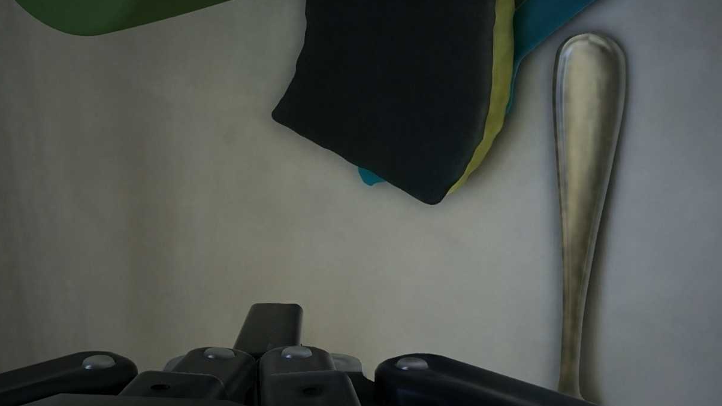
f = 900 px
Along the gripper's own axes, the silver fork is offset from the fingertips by 9.0cm to the right, 5.4cm up and 8.9cm forward.
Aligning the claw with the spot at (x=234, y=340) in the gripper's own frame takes 3.4cm to the left and 5.7cm down.
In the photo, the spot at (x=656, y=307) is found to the right of the gripper.
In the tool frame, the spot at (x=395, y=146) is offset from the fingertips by 3.2cm to the right, 3.7cm up and 10.6cm forward.
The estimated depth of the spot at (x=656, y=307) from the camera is 29.7cm.
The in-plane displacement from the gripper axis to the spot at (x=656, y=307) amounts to 11.9cm to the right and 1.7cm down.
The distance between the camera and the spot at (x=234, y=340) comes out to 40.3cm.
